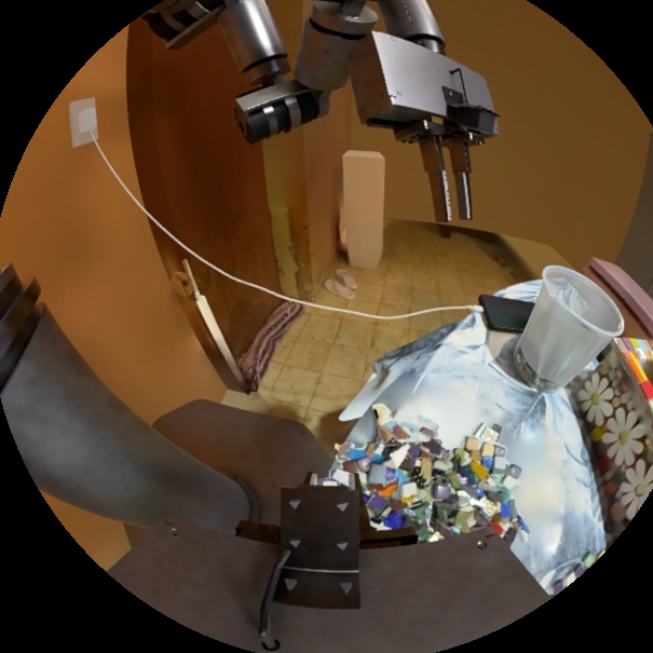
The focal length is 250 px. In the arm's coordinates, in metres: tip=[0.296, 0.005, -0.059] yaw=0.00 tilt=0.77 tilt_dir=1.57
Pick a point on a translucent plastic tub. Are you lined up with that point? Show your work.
Translucent plastic tub: at (555, 347)
Where the gripper would land if it went straight down: (333, 482)
Error right in the image: about 0.222 m
Error up in the image: about 0.081 m
Image right, in the arm's axes = (cos(yaw), sin(yaw)) = (cos(0.00), sin(0.00)) = (1.000, 0.000)
Image up, in the arm's axes = (-sin(yaw), cos(yaw)) = (0.000, 1.000)
Move = error right * image right + error up * image up = 0.222 * (1.000, 0.000) + 0.081 * (0.000, 1.000) = (0.222, 0.081) m
Target = tip + move = (0.296, 0.005) + (0.222, 0.081) = (0.518, 0.086) m
Distance to move = sqrt(0.222^2 + 0.081^2) = 0.236 m
Lined up (within 0.02 m)? 0.236 >= 0.02, so no
